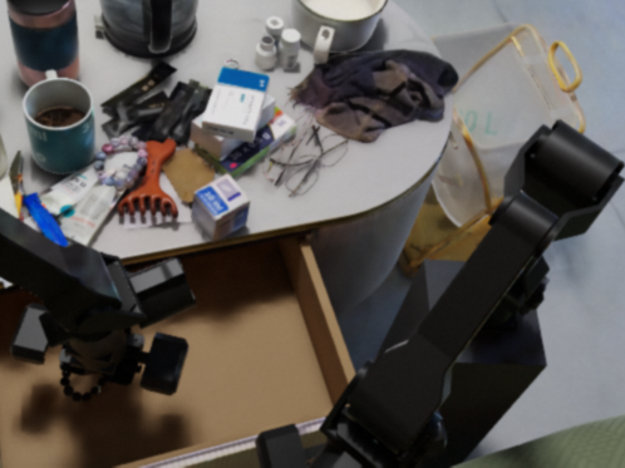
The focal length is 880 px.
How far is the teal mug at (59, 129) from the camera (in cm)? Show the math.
Real size ≈ 11.9 cm
Edges: (56, 76), (62, 172)
Size in pixels = sqrt((62 - 56)^2 + (172 - 76)^2) = 96 px
Distance = focal length * real size / size in pixels = 880 * 11.9 / 96 = 109.1 cm
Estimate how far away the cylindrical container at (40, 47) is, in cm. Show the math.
Real size ≈ 8.0 cm
Edges: (13, 50), (78, 44)
Size in pixels = sqrt((78 - 13)^2 + (50 - 44)^2) = 65 px
Distance = focal length * real size / size in pixels = 880 * 8.0 / 65 = 108.3 cm
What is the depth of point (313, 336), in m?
1.159
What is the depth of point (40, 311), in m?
0.977
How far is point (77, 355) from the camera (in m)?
0.919
